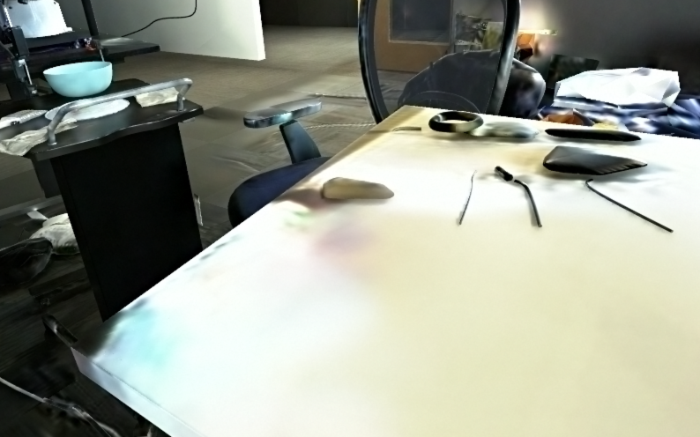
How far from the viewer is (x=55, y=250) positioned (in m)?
1.987

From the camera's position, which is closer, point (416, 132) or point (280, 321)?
point (280, 321)

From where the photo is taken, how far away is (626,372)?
351 mm

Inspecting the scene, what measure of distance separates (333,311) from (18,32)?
103.1 centimetres

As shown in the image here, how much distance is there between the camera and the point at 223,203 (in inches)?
92.85

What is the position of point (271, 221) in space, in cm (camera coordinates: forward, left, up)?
(56.8, 8.9, -0.4)

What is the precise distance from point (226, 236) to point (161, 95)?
882mm

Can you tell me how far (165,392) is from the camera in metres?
0.346

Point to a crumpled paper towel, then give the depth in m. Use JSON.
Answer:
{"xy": [28, 140], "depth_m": 1.008}

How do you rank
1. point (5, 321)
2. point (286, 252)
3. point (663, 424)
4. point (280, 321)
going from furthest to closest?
point (5, 321)
point (286, 252)
point (280, 321)
point (663, 424)

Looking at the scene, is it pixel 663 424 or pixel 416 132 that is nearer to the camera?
pixel 663 424

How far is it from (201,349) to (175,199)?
916 mm

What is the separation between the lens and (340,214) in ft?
1.890

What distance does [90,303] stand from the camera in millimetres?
1698

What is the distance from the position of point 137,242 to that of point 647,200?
1.037 m

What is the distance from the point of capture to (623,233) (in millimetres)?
514

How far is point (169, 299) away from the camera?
443 millimetres

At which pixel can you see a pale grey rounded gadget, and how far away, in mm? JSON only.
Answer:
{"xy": [495, 127], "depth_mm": 772}

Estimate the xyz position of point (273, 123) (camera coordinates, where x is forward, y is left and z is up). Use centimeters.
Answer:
(139.8, 21.1, 25.6)
